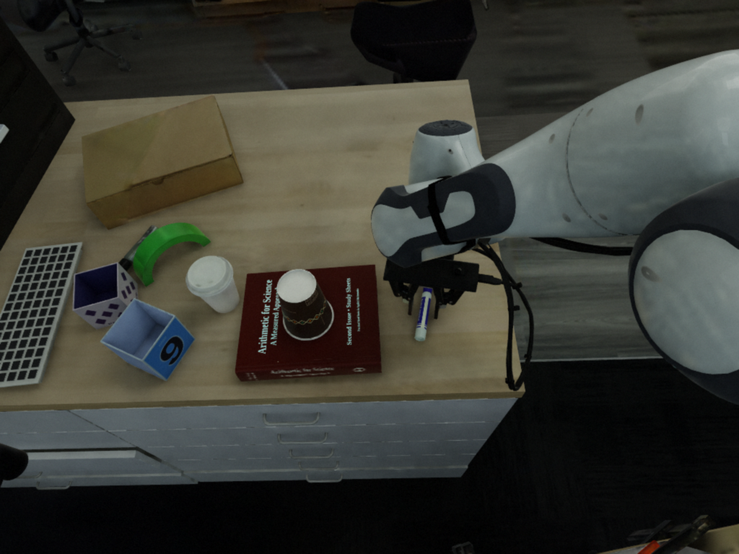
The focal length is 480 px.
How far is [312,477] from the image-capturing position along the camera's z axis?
1415 mm

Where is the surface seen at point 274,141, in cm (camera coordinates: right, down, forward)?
(-22.5, -32.3, 114.1)

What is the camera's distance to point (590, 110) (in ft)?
1.115

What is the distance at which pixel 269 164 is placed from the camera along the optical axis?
110.0 cm

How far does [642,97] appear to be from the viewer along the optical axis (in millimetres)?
297

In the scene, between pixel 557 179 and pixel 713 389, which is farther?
pixel 557 179

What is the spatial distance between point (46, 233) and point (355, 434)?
0.792 metres

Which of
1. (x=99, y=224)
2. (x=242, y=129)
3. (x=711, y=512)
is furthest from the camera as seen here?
(x=711, y=512)

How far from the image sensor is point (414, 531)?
4.791 feet

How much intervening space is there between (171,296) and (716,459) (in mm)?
1675

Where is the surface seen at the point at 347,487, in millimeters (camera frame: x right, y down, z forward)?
(-71, 674, 1540)

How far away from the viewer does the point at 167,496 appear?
1.561 m

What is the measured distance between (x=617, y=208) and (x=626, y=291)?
1724 mm

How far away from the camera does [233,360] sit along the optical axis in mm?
849

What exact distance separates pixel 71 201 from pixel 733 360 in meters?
1.220

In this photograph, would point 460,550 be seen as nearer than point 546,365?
Yes

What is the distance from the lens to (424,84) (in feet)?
3.990
